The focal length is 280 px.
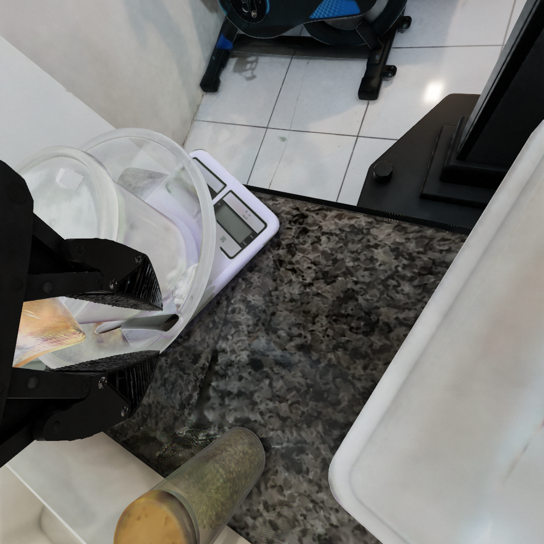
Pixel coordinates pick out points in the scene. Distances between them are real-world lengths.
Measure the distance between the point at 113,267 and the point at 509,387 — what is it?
247 mm

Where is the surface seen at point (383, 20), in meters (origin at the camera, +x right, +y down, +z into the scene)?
(0.445, -1.000, 1.103)

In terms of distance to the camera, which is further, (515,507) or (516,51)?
(516,51)

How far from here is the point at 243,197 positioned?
31.2cm

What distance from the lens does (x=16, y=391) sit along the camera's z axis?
0.080m

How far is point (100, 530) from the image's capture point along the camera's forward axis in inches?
8.55

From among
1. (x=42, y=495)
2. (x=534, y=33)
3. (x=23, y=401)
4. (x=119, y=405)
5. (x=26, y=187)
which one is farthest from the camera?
(x=534, y=33)

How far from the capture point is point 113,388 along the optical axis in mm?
124

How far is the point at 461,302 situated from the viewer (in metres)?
0.199

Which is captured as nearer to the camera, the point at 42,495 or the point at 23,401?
the point at 23,401

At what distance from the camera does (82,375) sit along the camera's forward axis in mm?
106

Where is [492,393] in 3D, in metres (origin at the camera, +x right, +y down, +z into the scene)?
(0.147, 0.081, 0.184)

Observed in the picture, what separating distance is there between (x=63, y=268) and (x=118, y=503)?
0.835 ft

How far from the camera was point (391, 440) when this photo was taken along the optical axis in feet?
0.652

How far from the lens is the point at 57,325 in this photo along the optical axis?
154 mm

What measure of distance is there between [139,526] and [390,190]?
901 mm

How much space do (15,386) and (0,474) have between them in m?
0.357

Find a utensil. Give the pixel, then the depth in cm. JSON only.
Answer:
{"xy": [164, 325], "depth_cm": 20.1}
